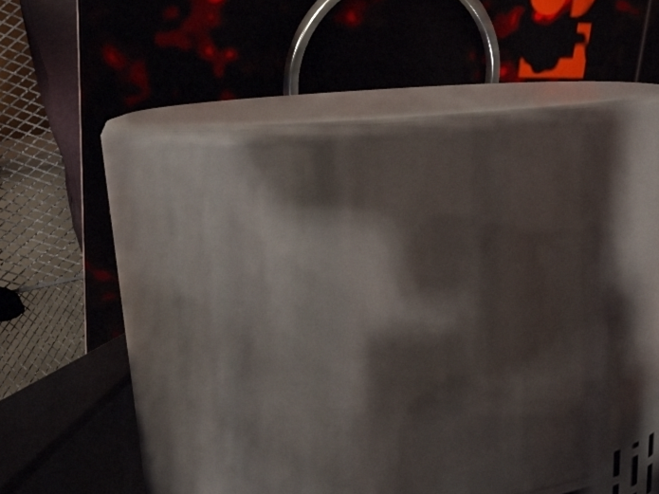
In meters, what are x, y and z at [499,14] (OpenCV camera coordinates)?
(0.036, -0.050, 0.214)

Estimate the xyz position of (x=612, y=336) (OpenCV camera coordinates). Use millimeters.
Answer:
(26, 8, 92)

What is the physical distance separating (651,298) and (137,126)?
0.050m

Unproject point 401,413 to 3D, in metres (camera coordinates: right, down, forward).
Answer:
(0.006, 0.014, 0.085)

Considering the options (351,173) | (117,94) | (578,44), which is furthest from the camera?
(578,44)

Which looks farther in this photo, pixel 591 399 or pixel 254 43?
pixel 254 43

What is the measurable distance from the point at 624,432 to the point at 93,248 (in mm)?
133

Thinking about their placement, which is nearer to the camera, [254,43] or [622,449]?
[622,449]

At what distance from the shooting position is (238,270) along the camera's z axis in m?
0.081

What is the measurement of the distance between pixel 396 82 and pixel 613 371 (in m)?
0.128

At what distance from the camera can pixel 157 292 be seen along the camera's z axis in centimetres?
8.5

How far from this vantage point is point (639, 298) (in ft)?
0.305

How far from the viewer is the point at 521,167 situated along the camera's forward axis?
0.083m

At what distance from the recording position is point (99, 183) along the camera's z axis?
0.199 meters

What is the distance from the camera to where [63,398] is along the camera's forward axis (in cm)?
9.1

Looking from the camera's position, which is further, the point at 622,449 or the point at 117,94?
the point at 117,94

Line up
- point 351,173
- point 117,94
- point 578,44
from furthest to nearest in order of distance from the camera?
point 578,44 → point 117,94 → point 351,173

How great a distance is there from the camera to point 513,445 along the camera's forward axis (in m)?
0.089

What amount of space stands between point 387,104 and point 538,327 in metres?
0.024

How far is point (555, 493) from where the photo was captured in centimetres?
9.2

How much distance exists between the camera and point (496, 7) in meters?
0.213
